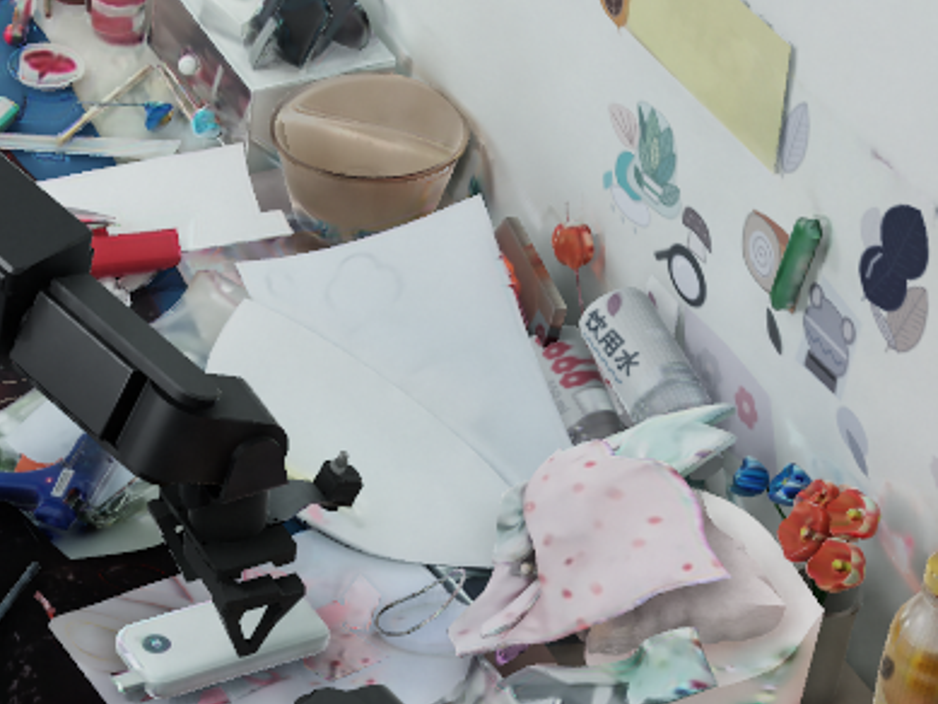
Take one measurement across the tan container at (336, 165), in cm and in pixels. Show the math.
True size ≈ 17.1 cm
Edge pixels: (284, 175), (467, 118)
Size in the image = √((467 − 284)² + (175 − 118)²) = 192 px
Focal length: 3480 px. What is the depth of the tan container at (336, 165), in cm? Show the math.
Distance = focal length × true size / size in the image = 3480 × 17.1 / 192 = 309.9 cm
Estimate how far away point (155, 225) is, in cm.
299.2
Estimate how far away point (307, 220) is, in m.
3.05
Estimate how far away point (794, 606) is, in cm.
254.1
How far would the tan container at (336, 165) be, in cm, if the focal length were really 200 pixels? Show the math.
Distance = focal length × true size / size in the image = 200 × 17.1 / 192 = 17.8 cm
